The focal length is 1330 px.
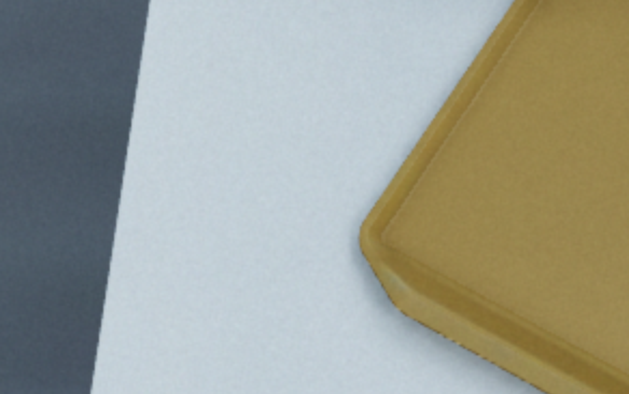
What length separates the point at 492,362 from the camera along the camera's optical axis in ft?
3.344

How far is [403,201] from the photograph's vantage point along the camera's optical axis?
3.669 feet

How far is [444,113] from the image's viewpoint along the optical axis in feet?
3.731

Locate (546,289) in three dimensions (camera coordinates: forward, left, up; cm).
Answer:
(106.7, -18.7, -7.5)

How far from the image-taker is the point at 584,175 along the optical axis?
110.6 cm

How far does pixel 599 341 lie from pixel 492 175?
0.170m

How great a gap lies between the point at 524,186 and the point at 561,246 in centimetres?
6.3

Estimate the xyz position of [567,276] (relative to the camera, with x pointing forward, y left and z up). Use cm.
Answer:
(106.9, -20.5, -6.5)

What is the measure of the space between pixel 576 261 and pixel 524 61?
0.644 feet

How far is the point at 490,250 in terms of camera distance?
1.089 metres

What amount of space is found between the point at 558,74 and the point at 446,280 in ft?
0.715

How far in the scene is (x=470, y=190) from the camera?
111.5cm

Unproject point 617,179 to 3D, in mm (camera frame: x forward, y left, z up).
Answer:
(1100, -253, 14)

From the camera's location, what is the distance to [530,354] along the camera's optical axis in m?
1.020

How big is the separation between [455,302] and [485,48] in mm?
241

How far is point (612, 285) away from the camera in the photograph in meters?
1.060

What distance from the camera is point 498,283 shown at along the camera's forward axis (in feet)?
3.527

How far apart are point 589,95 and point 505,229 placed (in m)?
0.146
